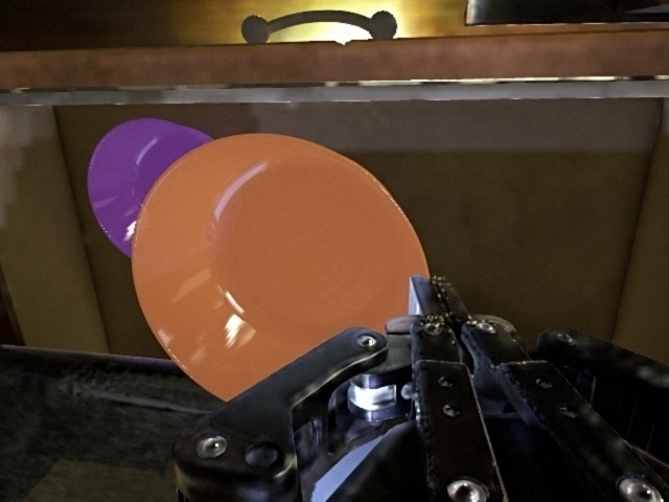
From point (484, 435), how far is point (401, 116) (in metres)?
0.300

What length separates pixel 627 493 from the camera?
0.071m

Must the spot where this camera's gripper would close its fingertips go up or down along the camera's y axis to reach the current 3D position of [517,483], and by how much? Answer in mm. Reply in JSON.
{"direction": "down", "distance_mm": 22}

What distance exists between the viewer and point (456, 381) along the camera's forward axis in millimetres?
97

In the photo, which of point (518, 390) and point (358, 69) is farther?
point (358, 69)

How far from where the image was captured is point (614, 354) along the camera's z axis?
0.373ft

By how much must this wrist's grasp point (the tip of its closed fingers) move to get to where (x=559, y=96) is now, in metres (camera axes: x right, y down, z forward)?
(0.085, -0.099, 0.076)

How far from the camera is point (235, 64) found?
9.77 inches

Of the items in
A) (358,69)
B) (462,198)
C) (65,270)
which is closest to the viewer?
(358,69)

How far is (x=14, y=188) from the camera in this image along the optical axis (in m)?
0.363

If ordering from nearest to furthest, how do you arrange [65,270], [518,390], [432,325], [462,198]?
[518,390]
[432,325]
[462,198]
[65,270]

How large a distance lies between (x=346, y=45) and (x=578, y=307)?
281mm

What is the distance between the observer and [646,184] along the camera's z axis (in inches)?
13.29

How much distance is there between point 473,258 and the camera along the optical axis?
381mm

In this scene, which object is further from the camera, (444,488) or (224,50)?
(224,50)

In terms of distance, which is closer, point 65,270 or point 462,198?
point 462,198

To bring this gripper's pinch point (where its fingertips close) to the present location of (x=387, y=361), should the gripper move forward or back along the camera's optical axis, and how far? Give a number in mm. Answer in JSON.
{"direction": "back", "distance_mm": 50}

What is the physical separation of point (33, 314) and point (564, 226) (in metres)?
0.428

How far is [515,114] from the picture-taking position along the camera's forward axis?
33.7 cm

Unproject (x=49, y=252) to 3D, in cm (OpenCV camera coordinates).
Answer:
(-24.2, 0.1, 40.1)

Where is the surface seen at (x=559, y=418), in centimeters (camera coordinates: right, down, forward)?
(4.1, 3.1, 8.7)

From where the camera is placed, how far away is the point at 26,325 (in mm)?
381

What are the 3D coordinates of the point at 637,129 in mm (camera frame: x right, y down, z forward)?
(209, -84, 326)

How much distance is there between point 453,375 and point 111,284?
0.428 metres

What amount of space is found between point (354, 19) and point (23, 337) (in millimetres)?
347

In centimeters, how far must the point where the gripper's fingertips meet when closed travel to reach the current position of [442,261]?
22.1

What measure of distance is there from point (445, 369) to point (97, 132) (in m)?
0.393
